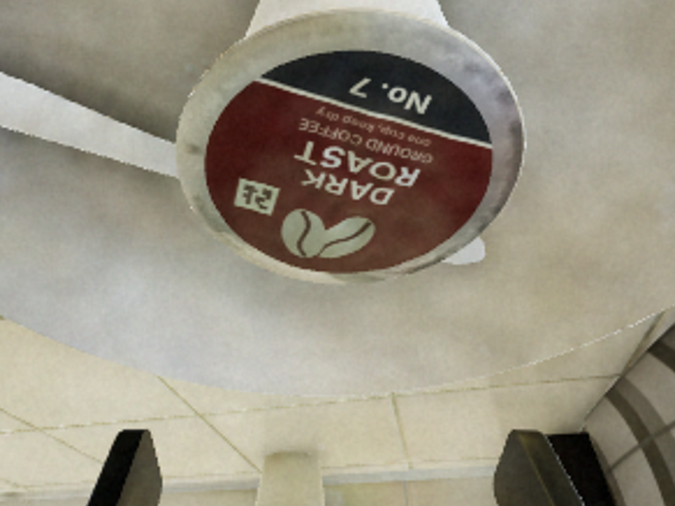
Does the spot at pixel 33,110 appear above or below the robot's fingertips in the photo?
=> above
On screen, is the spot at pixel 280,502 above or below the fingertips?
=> below
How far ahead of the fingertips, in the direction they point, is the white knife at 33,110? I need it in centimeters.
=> 1.6 centimeters
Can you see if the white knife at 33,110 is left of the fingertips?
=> yes
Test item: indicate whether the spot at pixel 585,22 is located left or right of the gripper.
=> right
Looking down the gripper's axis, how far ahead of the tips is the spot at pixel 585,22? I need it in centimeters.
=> 2.4 centimeters
